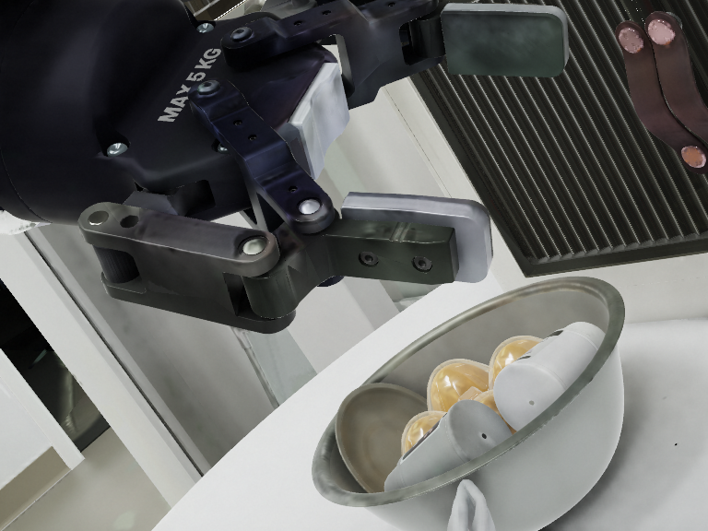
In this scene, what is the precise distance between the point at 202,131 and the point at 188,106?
0.54 inches

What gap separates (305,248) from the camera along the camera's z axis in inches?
11.44

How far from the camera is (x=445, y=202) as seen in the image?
0.287 m

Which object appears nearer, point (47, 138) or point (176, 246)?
point (176, 246)

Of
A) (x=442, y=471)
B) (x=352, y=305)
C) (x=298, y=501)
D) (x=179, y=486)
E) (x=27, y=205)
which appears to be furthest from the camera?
(x=179, y=486)

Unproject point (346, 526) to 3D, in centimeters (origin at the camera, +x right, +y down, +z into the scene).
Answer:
(-0.5, 17.1, 77.0)

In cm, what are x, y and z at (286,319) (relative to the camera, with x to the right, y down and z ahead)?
(-1.7, 1.4, 29.6)

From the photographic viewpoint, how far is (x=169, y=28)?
0.357 m

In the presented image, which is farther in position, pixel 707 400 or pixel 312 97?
pixel 707 400

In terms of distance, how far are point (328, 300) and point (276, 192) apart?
1057mm

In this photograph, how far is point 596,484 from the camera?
2.121 feet

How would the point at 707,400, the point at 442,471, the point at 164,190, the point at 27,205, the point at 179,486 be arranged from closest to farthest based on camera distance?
the point at 164,190 → the point at 27,205 → the point at 442,471 → the point at 707,400 → the point at 179,486

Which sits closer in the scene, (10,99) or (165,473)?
(10,99)

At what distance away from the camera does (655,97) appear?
0.641m

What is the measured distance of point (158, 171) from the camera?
0.321m

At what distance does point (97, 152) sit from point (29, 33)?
0.137 feet

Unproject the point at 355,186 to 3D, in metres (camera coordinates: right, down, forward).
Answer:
(0.002, -0.099, 1.475)

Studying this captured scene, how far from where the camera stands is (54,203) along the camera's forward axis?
35.0cm

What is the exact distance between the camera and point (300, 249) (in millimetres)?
290

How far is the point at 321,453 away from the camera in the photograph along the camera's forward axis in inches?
27.01

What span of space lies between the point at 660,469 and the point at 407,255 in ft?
1.261

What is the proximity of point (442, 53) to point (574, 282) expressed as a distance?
0.347 metres

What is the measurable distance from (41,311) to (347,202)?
5.840ft
